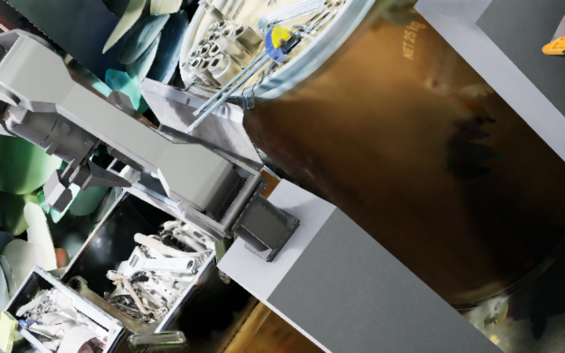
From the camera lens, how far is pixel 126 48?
258.5 centimetres

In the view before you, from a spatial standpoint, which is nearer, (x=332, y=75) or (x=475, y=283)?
(x=332, y=75)

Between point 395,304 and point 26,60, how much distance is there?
21.38 inches

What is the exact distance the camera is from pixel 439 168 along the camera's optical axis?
2.200 m

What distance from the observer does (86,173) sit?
82.52 inches

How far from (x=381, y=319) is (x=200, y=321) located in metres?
0.326

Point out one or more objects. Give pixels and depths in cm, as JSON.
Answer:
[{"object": "long screwdriver rods", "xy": [202, 116], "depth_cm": 204.6}, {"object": "silver adjustable wrench", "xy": [185, 265], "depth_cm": 217.2}, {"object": "socket", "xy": [240, 56], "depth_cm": 215.1}]

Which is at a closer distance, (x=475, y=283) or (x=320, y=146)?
(x=320, y=146)

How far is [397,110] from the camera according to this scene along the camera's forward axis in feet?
7.007

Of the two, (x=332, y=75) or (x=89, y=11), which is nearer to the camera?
(x=332, y=75)

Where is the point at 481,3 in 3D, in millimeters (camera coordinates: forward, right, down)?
(1804, 243, -211)

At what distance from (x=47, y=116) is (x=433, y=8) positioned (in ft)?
1.839

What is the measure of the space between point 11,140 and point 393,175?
72.7cm

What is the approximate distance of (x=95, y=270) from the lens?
234.8 centimetres

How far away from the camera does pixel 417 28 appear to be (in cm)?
212.5

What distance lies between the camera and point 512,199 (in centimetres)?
226.5

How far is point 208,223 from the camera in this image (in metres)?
1.751

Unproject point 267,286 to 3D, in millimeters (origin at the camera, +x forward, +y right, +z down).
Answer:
(1761, -17, 131)
